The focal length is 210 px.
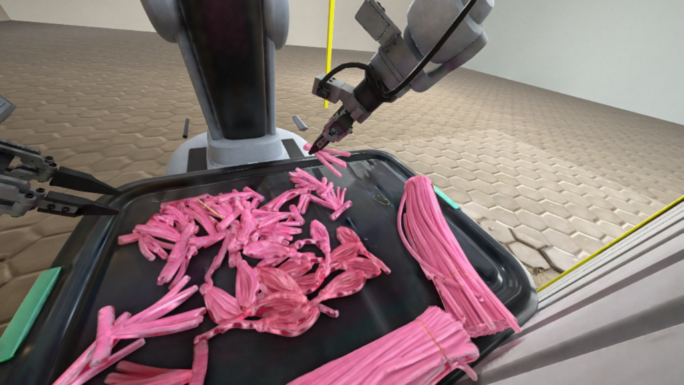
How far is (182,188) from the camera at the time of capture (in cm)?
42.5

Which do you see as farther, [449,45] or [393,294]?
[393,294]

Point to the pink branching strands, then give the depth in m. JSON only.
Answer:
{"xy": [333, 159], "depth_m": 0.422}

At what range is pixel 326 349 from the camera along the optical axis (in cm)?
24.4

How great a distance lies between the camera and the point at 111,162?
1111 mm

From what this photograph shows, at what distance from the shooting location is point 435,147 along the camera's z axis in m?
1.712

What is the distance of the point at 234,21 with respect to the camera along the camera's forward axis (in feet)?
1.402

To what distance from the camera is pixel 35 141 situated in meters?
1.172

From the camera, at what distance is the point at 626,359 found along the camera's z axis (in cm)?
8.1

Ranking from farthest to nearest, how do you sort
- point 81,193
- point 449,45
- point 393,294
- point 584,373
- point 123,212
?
1. point 81,193
2. point 123,212
3. point 393,294
4. point 449,45
5. point 584,373

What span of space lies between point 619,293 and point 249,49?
0.673m

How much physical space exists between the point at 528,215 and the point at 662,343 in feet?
4.675

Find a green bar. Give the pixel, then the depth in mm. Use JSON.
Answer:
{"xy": [21, 320], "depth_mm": 227}

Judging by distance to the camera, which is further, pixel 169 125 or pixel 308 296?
pixel 169 125

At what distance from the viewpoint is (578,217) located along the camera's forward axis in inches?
47.04

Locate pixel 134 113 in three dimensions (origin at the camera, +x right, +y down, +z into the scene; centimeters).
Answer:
(-157.7, -59.7, 157.7)

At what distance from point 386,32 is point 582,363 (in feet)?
1.140

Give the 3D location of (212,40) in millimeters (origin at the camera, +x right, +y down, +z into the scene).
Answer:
(-276, -323, 440)

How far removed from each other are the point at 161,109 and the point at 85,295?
1996 millimetres
